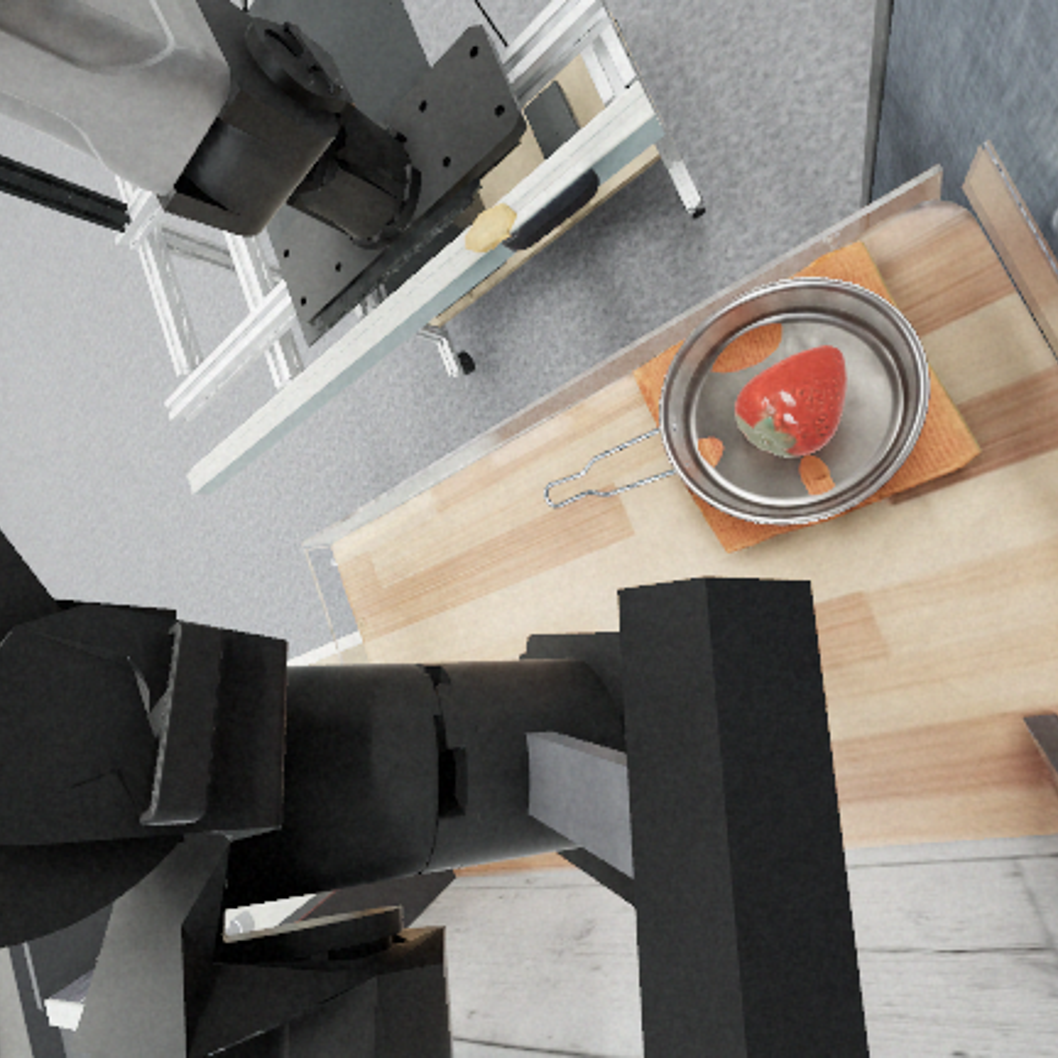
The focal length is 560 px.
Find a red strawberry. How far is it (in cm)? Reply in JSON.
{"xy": [794, 385], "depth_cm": 21.6}
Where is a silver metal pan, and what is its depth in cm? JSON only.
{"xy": [882, 427], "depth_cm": 23.4}
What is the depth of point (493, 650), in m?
0.36
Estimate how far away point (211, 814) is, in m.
0.09
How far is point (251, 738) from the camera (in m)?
0.10
